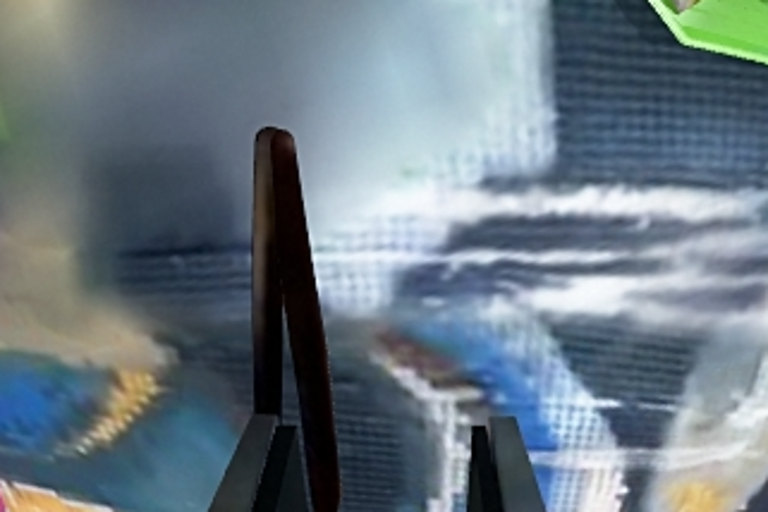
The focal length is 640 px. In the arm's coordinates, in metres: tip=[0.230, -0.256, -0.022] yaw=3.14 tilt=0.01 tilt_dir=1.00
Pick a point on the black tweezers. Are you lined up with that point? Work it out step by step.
Black tweezers: pixel (285, 285)
Spot straight below the gripper: (392, 351)
Error right in the image ≈ -0.020 m
Error up in the image ≈ 0.017 m
Image right, in the arm's axes = (cos(yaw), sin(yaw)) = (cos(3.14), sin(3.14)) = (-1.000, 0.002)
Image up, in the arm's axes = (-sin(yaw), cos(yaw)) = (-0.002, -1.000)
Move = error right · image right + error up · image up = -0.020 · (-1.000, 0.002) + 0.017 · (-0.002, -1.000) = (0.020, -0.017) m
Goal = tip + move = (0.230, -0.256) + (0.020, -0.017) = (0.250, -0.273) m
Length of the move = √(0.020² + (-0.017)²) = 0.026 m
Lined up (within 0.02 m)? 0.026 ≥ 0.02, so no
